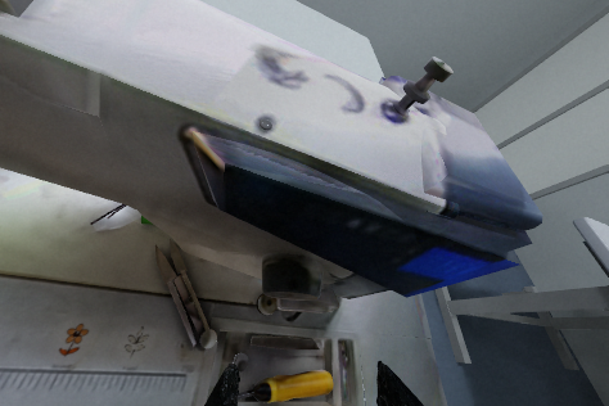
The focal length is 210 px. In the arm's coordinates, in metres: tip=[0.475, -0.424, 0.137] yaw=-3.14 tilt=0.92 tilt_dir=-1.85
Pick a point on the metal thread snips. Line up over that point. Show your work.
Metal thread snips: at (188, 298)
Spot straight below the gripper: (237, 344)
Error right in the image ≈ -0.062 m
Error up in the image ≈ 0.044 m
Image right, in the arm's axes = (cos(yaw), sin(yaw)) = (cos(-3.14), sin(-3.14)) = (-1.000, -0.002)
Image up, in the arm's axes = (-sin(yaw), cos(yaw)) = (0.002, -1.000)
Move = error right · image right + error up · image up = -0.062 · (-1.000, -0.002) + 0.044 · (0.002, -1.000) = (0.062, -0.044) m
Target = tip + move = (0.475, -0.424) + (0.062, -0.044) = (0.537, -0.468) m
Length of the move = √(0.062² + (-0.044)²) = 0.076 m
Already lined up (within 0.02 m)? 0.076 ≥ 0.02, so no
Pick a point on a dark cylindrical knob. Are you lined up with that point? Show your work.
Dark cylindrical knob: at (301, 280)
Spot straight below the gripper: (237, 344)
Error right in the image ≈ 0.017 m
Error up in the image ≈ 0.048 m
Image right, in the arm's axes = (cos(yaw), sin(yaw)) = (cos(-3.14), sin(-3.14)) = (-1.000, -0.002)
Image up, in the arm's axes = (-sin(yaw), cos(yaw)) = (0.002, -1.000)
Move = error right · image right + error up · image up = 0.017 · (-1.000, -0.002) + 0.048 · (0.002, -1.000) = (-0.017, -0.048) m
Target = tip + move = (0.475, -0.424) + (-0.017, -0.048) = (0.458, -0.472) m
Length of the move = √((-0.017)² + (-0.048)²) = 0.051 m
Lined up (within 0.02 m)? 0.051 ≥ 0.02, so no
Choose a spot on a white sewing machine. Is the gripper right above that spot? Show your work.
White sewing machine: at (77, 111)
Spot straight below the gripper: (237, 344)
Error right in the image ≈ -0.109 m
Error up in the image ≈ 0.087 m
Image right, in the arm's axes = (cos(yaw), sin(yaw)) = (cos(-3.14), sin(-3.14)) = (-1.000, -0.002)
Image up, in the arm's axes = (-sin(yaw), cos(yaw)) = (0.002, -1.000)
Move = error right · image right + error up · image up = -0.109 · (-1.000, -0.002) + 0.087 · (0.002, -1.000) = (0.109, -0.087) m
Target = tip + move = (0.475, -0.424) + (0.109, -0.087) = (0.584, -0.511) m
Length of the move = √(0.109² + (-0.087)²) = 0.139 m
Lined up (within 0.02 m)? 0.139 ≥ 0.02, so no
